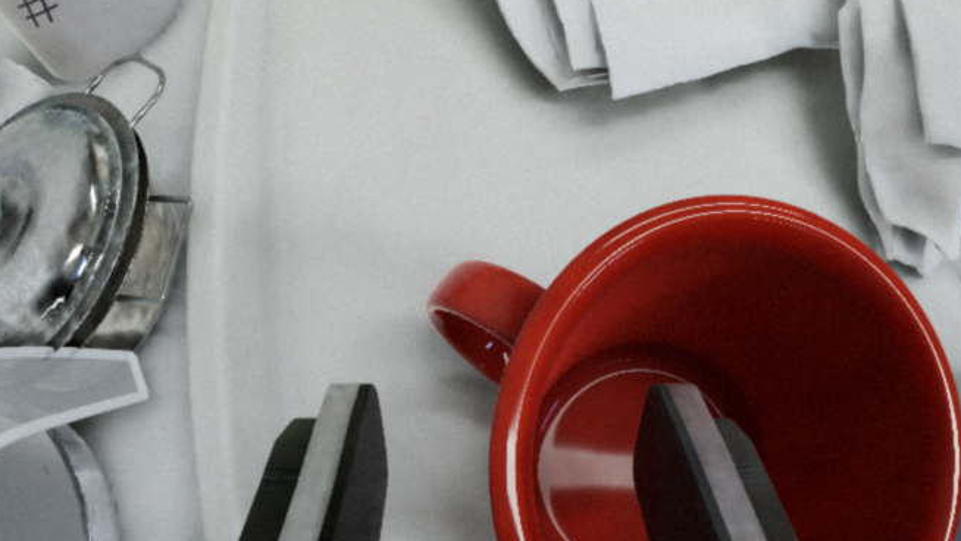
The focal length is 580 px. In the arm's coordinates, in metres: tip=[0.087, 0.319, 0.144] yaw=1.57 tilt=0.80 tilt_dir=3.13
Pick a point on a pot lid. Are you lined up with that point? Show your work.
Pot lid: pixel (36, 255)
Going straight down, the gripper lands at: (497, 448)
Error right in the picture ≈ -0.129 m
Error up in the picture ≈ 0.044 m
Picture right, in the arm's axes = (cos(yaw), sin(yaw)) = (cos(1.57), sin(1.57)) = (0.001, 1.000)
Picture up, in the arm's axes = (-sin(yaw), cos(yaw)) = (-1.000, 0.001)
Move = error right × picture right + error up × picture up = -0.129 × (0.001, 1.000) + 0.044 × (-1.000, 0.001) = (-0.044, -0.129) m
Target = tip + move = (0.087, 0.319) + (-0.044, -0.129) = (0.043, 0.190) m
Length of the move = √((-0.044)² + (-0.129)²) = 0.136 m
Lined up (within 0.02 m)? 0.136 ≥ 0.02, so no
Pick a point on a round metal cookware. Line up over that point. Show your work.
Round metal cookware: pixel (113, 113)
Going straight down, the gripper lands at: (497, 448)
Error right in the picture ≈ -0.121 m
Error up in the picture ≈ 0.095 m
Picture right, in the arm's axes = (cos(yaw), sin(yaw)) = (cos(1.57), sin(1.57)) = (0.001, 1.000)
Picture up, in the arm's axes = (-sin(yaw), cos(yaw)) = (-1.000, 0.001)
Move = error right × picture right + error up × picture up = -0.121 × (0.001, 1.000) + 0.095 × (-1.000, 0.001) = (-0.095, -0.121) m
Target = tip + move = (0.087, 0.319) + (-0.095, -0.121) = (-0.008, 0.198) m
Length of the move = √((-0.095)² + (-0.121)²) = 0.154 m
Lined up to begin with (within 0.02 m)? 0.154 ≥ 0.02, so no
